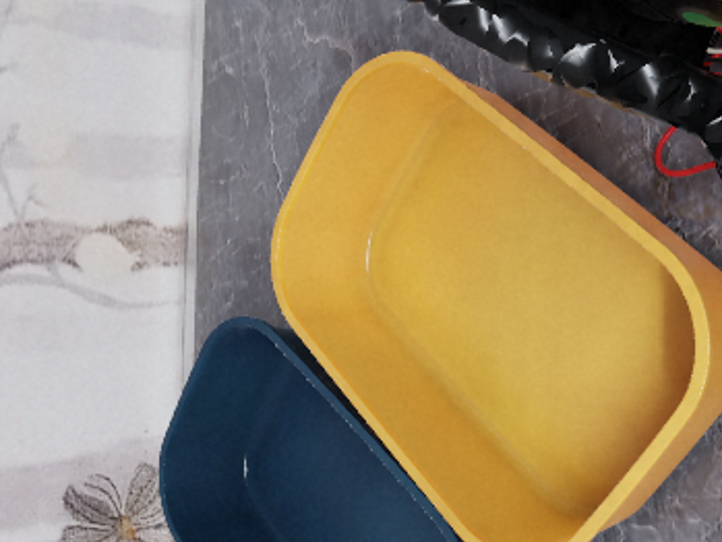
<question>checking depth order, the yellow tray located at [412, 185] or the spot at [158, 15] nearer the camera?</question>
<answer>The yellow tray located at [412, 185]</answer>
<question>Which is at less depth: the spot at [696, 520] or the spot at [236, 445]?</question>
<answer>The spot at [696, 520]</answer>
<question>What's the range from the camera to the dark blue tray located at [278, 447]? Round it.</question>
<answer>Approx. 66 cm</answer>
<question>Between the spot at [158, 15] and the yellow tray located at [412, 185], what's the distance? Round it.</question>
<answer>Approx. 29 cm</answer>
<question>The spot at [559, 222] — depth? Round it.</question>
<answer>Approx. 52 cm</answer>
